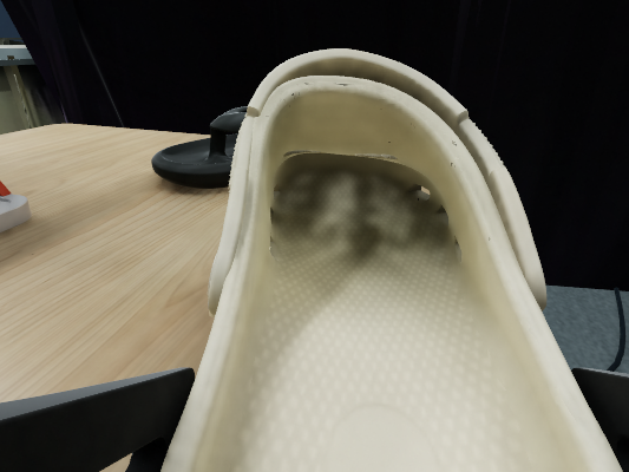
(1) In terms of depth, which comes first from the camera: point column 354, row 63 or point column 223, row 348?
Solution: point column 223, row 348
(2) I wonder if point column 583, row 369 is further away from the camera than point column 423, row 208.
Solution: no
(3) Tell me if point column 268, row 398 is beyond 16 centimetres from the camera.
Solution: no
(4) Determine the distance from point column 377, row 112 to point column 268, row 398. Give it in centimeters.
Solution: 9.6
